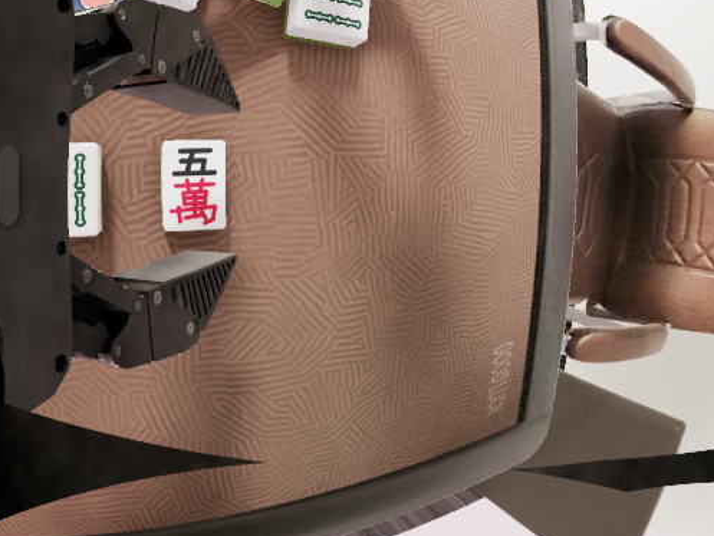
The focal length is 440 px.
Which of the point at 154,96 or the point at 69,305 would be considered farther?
the point at 154,96

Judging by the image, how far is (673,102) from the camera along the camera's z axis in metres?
0.759

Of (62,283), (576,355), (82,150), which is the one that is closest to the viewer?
(62,283)

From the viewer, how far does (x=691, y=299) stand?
745 mm

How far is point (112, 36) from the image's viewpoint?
10.0 cm

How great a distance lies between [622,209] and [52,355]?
1036 millimetres

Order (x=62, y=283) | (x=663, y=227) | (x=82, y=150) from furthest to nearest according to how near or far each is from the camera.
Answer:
(x=663, y=227) → (x=82, y=150) → (x=62, y=283)

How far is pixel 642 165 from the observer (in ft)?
2.691

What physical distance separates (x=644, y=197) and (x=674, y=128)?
0.569ft

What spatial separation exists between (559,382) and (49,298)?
4.379 feet

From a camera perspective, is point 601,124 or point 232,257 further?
point 601,124

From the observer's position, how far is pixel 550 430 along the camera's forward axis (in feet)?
3.973

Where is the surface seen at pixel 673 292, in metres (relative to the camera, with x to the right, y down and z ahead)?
(0.674, 0.061, 0.777)

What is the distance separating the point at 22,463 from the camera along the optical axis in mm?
13

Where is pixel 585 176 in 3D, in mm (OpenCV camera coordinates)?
(484, -191, 836)

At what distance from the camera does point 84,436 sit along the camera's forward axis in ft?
0.053

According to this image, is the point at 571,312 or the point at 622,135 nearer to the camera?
the point at 622,135

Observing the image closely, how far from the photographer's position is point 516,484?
1340mm

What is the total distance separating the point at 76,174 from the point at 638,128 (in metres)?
1.035

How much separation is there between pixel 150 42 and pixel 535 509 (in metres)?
1.591

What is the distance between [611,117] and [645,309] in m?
0.441

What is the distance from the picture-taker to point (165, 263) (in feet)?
0.562

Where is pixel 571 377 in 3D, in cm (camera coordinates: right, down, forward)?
(62.6, 32.8, 117.2)
